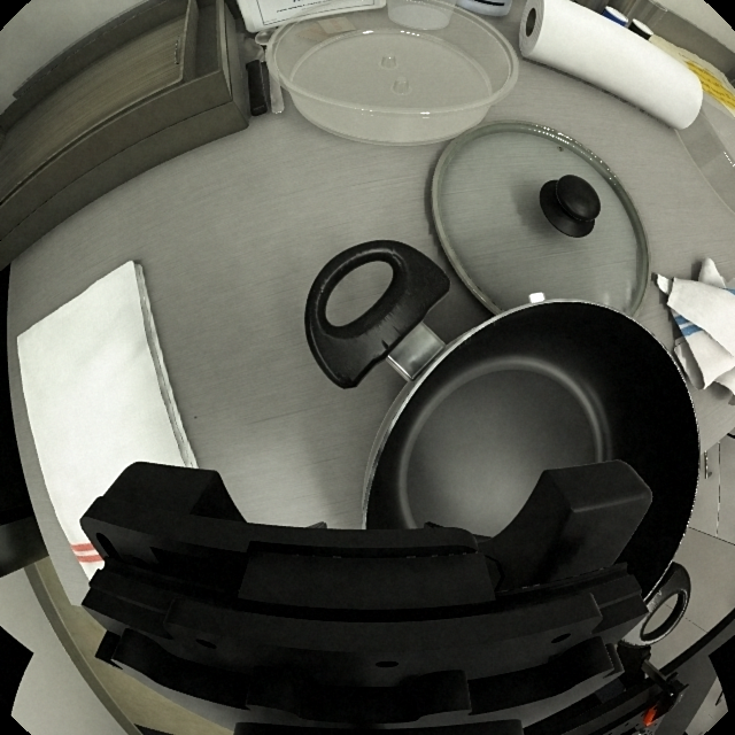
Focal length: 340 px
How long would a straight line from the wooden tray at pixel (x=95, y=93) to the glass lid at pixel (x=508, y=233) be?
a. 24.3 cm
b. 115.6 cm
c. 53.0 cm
c
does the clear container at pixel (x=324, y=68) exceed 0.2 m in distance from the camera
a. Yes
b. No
a
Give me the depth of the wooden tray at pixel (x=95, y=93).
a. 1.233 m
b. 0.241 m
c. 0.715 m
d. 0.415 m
b
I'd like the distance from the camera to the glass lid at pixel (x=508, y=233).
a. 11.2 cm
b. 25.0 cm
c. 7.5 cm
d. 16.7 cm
b
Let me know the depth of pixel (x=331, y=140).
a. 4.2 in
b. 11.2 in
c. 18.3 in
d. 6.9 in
b
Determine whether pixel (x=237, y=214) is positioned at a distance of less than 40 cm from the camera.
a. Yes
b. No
a
